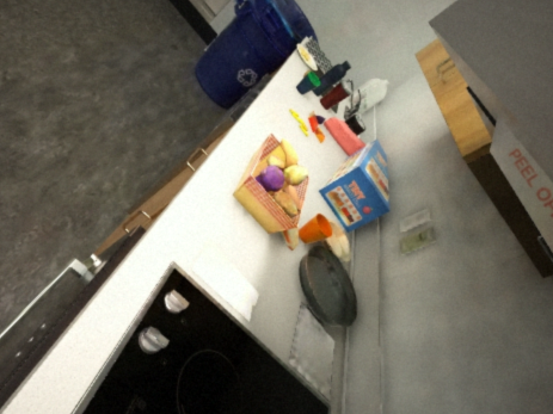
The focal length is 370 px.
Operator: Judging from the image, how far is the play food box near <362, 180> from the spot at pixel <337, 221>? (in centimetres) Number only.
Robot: 18
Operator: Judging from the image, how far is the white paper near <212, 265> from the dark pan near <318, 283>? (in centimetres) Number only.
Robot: 39
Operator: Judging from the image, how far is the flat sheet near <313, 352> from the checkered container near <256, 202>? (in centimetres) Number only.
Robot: 39
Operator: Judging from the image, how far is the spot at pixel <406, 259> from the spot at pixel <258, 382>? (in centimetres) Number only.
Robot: 64
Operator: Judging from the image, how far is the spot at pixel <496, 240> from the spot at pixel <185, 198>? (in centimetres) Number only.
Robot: 79
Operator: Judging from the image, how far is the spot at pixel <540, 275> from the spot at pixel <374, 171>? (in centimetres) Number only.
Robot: 68
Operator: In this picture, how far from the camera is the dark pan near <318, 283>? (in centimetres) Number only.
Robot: 105
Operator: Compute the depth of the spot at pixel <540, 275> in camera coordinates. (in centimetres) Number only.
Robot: 81
